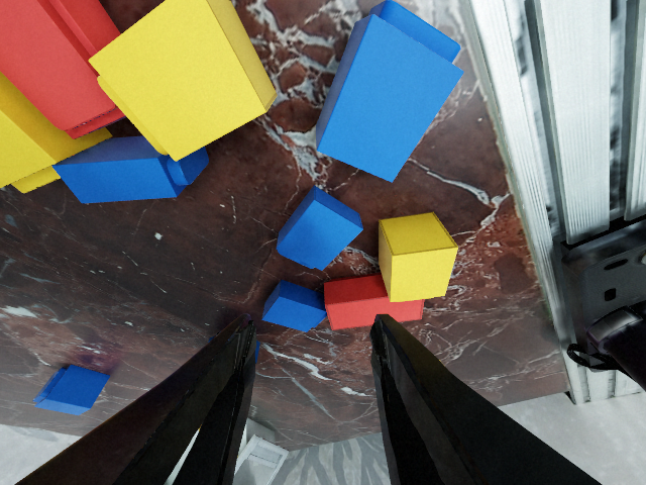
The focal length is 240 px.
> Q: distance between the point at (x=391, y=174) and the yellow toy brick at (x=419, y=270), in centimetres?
Approx. 5.9 cm.
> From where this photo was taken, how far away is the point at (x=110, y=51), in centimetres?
Approx. 6.5 cm.
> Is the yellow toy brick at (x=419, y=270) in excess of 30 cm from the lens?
Nope.
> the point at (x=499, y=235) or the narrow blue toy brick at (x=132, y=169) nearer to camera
The narrow blue toy brick at (x=132, y=169).
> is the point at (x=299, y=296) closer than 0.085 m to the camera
Nope.
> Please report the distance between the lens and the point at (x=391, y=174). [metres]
Approx. 0.091 m.
